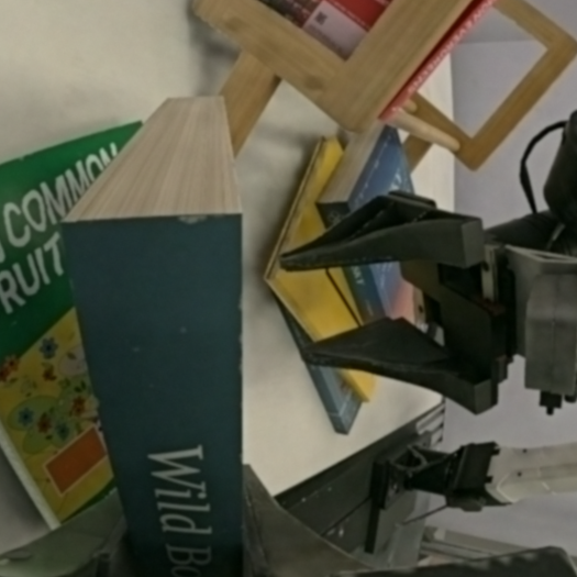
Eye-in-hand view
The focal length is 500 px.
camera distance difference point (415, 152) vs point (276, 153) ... 0.178 m.
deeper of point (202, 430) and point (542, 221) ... Point (542, 221).
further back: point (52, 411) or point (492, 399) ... Point (492, 399).
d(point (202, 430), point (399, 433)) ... 0.690 m.
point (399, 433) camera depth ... 0.702 m.
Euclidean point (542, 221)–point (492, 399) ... 0.114 m.
